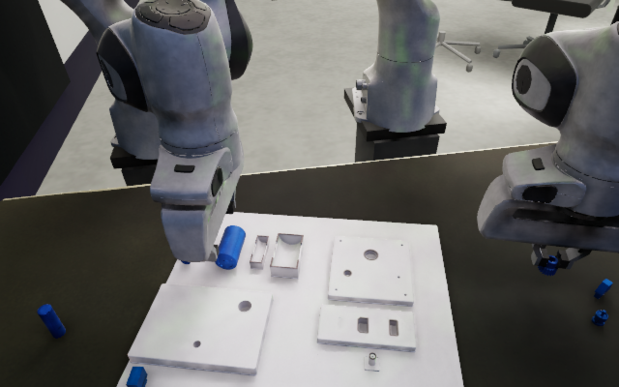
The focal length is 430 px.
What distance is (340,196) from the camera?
2.429 ft

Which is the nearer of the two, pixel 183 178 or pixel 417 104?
pixel 183 178

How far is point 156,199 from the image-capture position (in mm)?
443

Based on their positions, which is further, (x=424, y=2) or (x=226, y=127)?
(x=424, y=2)

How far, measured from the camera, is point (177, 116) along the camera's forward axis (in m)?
0.427

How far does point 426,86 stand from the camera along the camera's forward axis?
83.9 centimetres

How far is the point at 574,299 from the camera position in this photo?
0.566 metres

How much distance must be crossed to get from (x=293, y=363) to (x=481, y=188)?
459 mm

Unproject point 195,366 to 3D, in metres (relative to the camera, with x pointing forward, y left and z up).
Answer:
(0.488, 0.130, -0.197)

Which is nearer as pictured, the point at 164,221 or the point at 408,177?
the point at 164,221

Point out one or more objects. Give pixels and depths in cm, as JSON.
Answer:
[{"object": "blue rod", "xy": [45, 314], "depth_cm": 50.6}, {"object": "blue small block", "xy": [135, 381], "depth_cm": 45.5}, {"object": "large blue cylinder", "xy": [231, 256], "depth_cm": 58.9}]

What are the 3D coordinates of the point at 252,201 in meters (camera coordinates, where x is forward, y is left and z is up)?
(0.735, 0.097, -0.014)

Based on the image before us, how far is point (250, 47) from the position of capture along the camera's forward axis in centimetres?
53.5

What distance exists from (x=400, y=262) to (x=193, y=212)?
30.3 cm

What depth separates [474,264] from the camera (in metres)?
0.616

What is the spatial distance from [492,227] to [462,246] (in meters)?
0.141

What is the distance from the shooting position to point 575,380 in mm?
481

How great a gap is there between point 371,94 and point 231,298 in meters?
0.509
